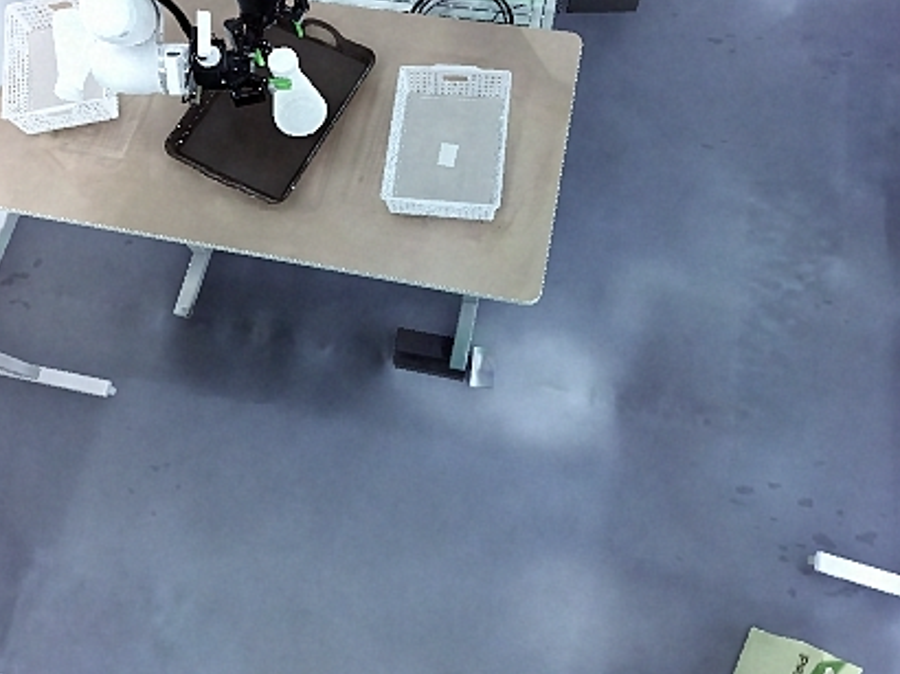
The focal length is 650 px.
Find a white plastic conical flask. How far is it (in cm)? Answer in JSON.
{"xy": [301, 104], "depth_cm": 122.6}
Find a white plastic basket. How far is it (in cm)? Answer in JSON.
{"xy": [431, 139], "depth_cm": 127.9}
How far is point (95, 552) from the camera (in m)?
1.96
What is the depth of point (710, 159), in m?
2.21
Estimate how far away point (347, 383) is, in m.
2.06
